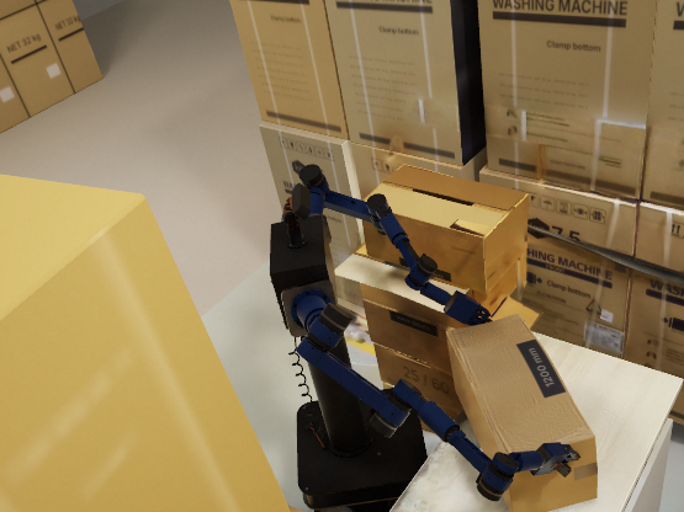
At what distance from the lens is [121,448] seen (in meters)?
1.100

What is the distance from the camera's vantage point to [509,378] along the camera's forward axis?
2165mm

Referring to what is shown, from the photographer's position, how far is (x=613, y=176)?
2.538m

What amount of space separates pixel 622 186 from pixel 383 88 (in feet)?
3.374

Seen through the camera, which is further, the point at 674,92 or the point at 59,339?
the point at 674,92

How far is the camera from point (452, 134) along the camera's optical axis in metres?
2.877

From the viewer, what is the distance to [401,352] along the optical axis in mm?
3123

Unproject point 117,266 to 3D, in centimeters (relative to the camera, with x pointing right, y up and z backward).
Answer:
(-33.2, -1.6, -104.0)

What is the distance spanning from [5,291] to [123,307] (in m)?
0.185

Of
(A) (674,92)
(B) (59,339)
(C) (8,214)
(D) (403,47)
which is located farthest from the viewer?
(D) (403,47)

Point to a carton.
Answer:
[396, 328]

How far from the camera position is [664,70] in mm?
2222

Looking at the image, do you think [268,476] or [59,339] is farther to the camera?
[268,476]

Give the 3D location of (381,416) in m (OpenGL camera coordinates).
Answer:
(0.109, -0.447, -1.968)

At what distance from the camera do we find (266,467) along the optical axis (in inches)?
57.95

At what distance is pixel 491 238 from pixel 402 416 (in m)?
0.806

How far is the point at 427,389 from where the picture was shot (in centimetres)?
316.2

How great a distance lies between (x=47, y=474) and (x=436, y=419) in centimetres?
111.6
